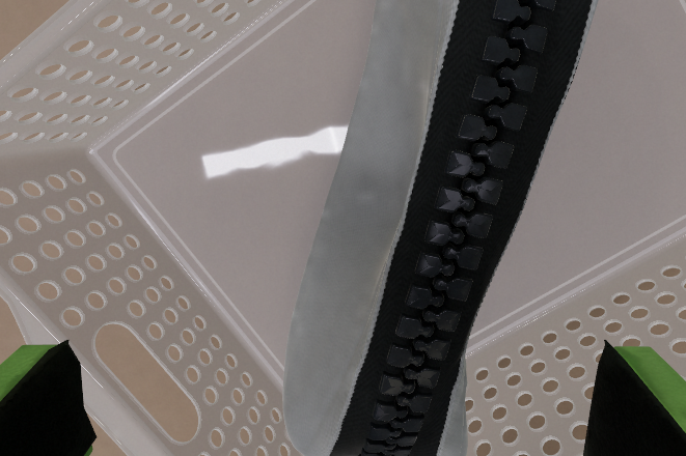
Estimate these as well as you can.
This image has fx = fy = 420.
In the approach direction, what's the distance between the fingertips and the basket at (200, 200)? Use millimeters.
117 millimeters

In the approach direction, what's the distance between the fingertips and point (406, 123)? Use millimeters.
80 millimeters

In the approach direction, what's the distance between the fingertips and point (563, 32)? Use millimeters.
36 millimeters

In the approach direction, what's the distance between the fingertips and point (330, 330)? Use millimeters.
50 millimeters

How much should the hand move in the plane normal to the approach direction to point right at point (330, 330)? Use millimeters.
6 millimeters to the left, 35 millimeters down

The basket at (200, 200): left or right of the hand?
Left

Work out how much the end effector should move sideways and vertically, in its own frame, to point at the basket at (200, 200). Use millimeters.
71 millimeters to the left, 13 millimeters down

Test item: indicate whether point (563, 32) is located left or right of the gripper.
Right

